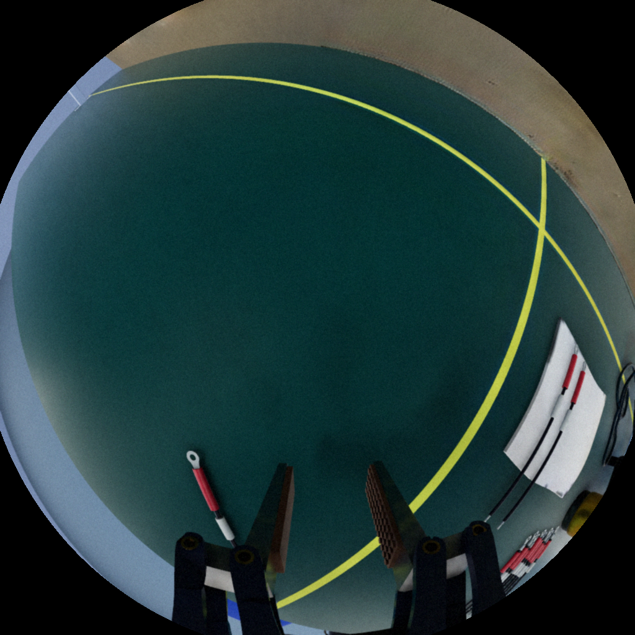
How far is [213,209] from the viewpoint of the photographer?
0.163 metres

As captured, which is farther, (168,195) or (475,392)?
(168,195)

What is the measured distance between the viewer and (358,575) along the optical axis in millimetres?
114

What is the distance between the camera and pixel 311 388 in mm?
143

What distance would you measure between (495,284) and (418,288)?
78mm

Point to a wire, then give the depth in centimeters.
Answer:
[213, 502], 12.2 centimeters

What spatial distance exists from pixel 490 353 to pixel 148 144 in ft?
1.440

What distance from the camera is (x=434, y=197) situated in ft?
0.541

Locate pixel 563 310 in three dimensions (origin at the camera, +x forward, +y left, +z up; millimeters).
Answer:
(150, -268, 8)

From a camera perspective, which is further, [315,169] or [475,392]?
[315,169]

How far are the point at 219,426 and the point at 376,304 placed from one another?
13.7 centimetres

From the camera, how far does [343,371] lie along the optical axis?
0.144 meters

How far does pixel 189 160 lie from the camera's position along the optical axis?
0.175m

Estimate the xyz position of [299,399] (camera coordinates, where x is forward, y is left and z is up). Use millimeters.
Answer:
(142, 12, -52)

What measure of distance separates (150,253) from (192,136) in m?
0.154

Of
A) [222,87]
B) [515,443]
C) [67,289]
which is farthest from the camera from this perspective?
[222,87]

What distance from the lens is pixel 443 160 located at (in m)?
0.173

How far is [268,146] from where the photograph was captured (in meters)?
0.174
